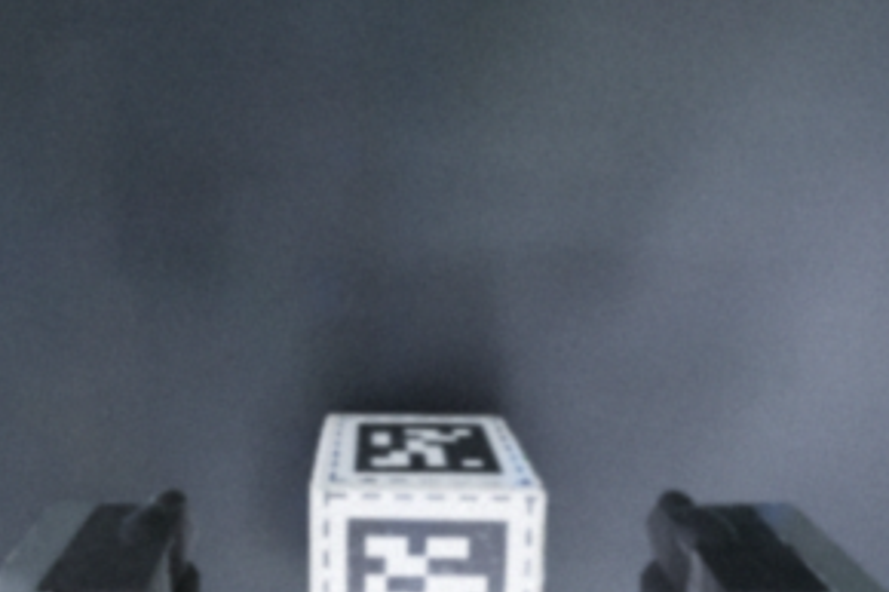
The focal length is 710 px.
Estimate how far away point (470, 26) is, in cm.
11.0
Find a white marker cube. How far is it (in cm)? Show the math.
Pixel: (424, 544)
Opposite edges: (309, 559), (541, 559)
Span in pixels = 541 − 309 = 232 px
Real span ≈ 2.9 cm
Distance = focal length × real span / span in pixels = 710 × 2.9 / 232 = 8.9 cm
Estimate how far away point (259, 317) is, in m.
0.12
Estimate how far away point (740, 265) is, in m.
0.12
